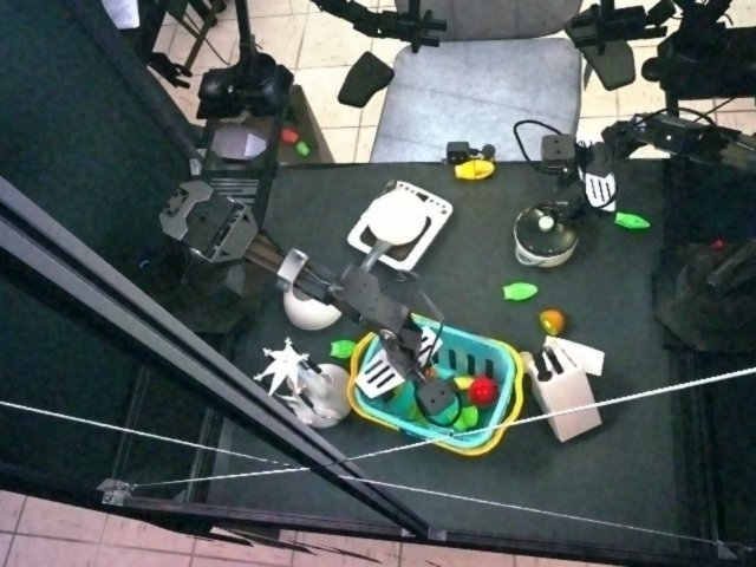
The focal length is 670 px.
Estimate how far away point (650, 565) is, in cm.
102.3
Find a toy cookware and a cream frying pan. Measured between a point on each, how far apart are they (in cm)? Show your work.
Toy cookware: at (532, 234), depth ~ 122.7 cm
Cream frying pan: at (403, 221), depth ~ 133.5 cm
Offset in the image plane ~ 23.5 cm
Depth offset = 133.5 - 122.7 = 10.8 cm
Distance = sqrt(offset in the image plane**2 + depth offset**2) = sqrt(23.5**2 + 10.8**2) = 25.9 cm
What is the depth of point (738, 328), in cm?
111.1
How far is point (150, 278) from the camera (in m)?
1.34
